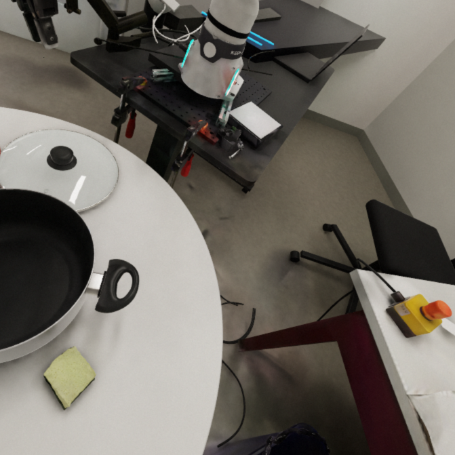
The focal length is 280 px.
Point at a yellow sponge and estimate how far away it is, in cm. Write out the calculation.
Location: (68, 367)
Opposite edges: (54, 359), (81, 392)
Apparent size = √((81 - 54)² + (392 - 359)²) = 43 px
Actual size ≈ 6.0 cm
Depth = focal length × actual size / apparent size = 280 × 6.0 / 43 = 39.1 cm
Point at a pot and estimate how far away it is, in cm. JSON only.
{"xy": [36, 268], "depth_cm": 49.1}
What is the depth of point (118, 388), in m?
0.431
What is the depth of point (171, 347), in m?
0.491
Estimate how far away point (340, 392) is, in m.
1.316
